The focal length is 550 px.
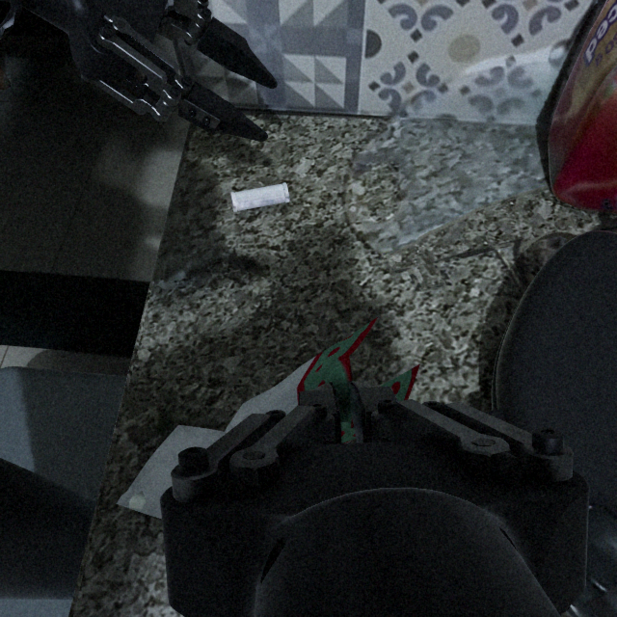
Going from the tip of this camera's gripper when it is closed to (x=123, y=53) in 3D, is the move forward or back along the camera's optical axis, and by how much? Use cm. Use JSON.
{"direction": "forward", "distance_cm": 7.3}

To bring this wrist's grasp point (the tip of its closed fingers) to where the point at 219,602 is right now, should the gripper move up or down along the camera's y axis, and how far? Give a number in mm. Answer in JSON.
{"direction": "down", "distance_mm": 23}

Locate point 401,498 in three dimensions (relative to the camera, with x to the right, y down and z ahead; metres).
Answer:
(0.015, 0.031, 0.089)

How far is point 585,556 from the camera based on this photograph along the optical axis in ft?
0.387

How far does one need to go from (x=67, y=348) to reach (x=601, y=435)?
3.885 feet

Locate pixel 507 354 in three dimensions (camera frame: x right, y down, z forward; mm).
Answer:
(137, 32, 379)

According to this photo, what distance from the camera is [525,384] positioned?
0.357 meters

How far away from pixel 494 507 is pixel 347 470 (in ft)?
0.111

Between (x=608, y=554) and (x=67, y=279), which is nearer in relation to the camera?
(x=608, y=554)

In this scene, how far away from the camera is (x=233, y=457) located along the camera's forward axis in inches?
4.87

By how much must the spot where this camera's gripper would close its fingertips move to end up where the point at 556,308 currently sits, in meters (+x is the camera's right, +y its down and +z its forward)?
(0.158, -0.034, 0.145)

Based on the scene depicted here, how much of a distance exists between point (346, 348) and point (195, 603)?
0.169 m

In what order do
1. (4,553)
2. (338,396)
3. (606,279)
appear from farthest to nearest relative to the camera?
(4,553)
(606,279)
(338,396)

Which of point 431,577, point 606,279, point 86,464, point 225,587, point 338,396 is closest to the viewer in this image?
point 431,577

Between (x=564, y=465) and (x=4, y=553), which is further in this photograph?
(x=4, y=553)

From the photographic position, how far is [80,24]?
0.307 meters

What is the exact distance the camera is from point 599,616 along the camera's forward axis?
0.303 meters

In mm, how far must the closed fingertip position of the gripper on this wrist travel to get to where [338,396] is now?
14

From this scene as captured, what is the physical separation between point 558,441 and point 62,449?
0.933 meters

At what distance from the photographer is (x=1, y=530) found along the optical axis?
1.583 feet

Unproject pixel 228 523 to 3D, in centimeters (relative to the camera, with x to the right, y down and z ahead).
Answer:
(-1.6, 4.2, 10.9)

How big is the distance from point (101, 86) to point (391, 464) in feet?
0.989

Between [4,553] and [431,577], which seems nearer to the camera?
[431,577]

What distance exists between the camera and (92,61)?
1.025ft

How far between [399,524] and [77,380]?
97.7 cm

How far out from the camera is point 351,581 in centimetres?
7.1

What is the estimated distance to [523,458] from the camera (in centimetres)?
12.1
